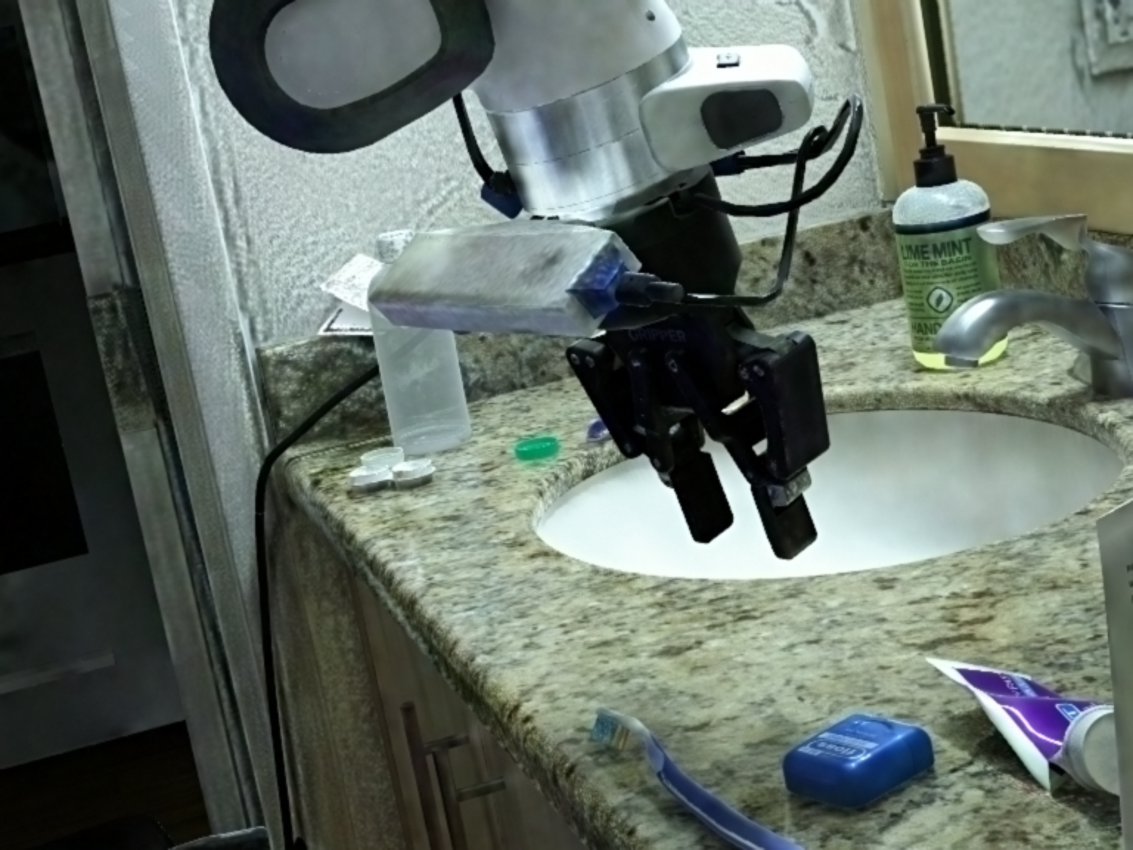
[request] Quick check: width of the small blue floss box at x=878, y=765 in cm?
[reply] 5.4 centimetres
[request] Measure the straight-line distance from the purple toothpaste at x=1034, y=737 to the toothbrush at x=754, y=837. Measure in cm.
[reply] 12.1 centimetres
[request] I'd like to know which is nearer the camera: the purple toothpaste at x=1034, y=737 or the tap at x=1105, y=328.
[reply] the purple toothpaste
